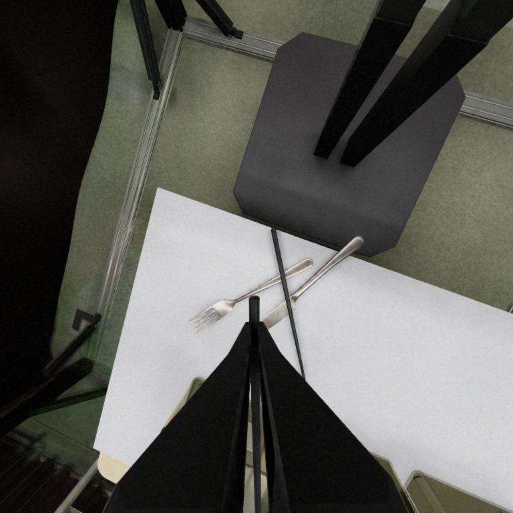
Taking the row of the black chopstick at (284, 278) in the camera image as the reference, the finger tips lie below it.
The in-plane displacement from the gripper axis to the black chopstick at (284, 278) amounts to 4 centimetres right and 3 centimetres down.
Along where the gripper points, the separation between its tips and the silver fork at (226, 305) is 13 centimetres.
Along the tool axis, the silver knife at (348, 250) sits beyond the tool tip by 12 centimetres.
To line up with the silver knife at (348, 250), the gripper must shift right.
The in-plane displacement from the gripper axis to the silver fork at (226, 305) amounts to 4 centimetres left and 8 centimetres down.
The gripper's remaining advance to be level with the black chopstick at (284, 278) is 12 centimetres.
